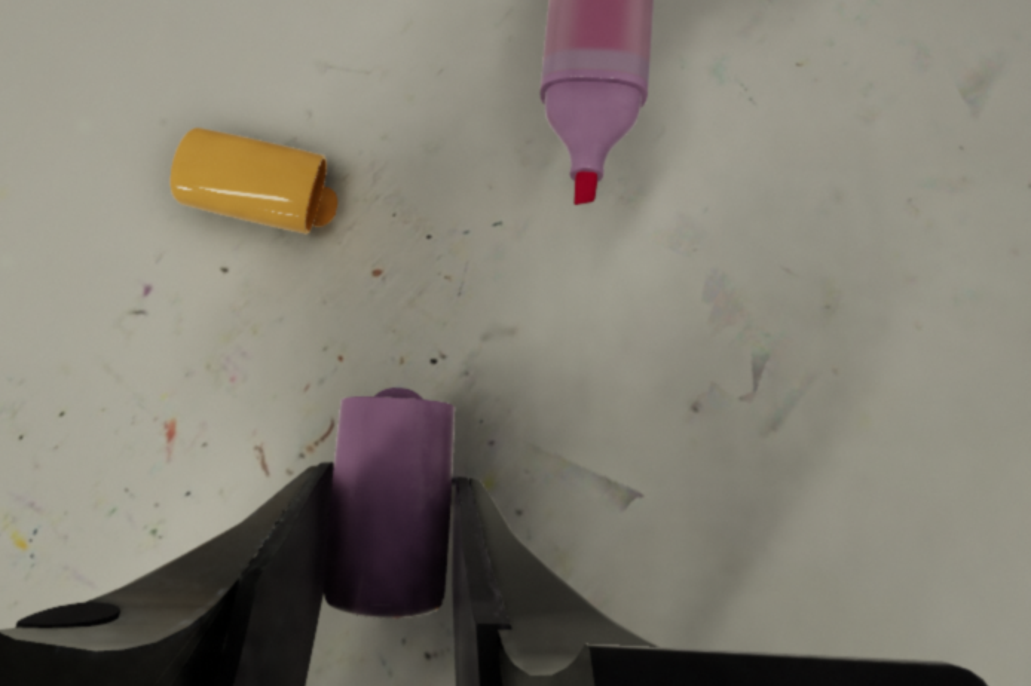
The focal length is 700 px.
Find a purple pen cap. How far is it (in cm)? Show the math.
Pixel: (395, 447)
Edges: (382, 618), (399, 387)
Size in the image = sqrt((399 - 382)^2 + (618 - 387)^2) = 232 px
Physical size ≈ 4.8 cm
Distance from the camera = focal length * physical size / size in the image = 700 * 4.8 / 232 = 14.5 cm
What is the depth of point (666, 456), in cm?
20.4
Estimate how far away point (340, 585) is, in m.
0.129
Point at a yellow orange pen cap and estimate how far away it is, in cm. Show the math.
Pixel: (268, 174)
Edges: (172, 161), (337, 199)
Size in the image = sqrt((337 - 172)^2 + (199 - 161)^2) = 169 px
Physical size ≈ 4.7 cm
Distance from the camera = focal length * physical size / size in the image = 700 * 4.7 / 169 = 19.5 cm
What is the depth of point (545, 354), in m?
0.210
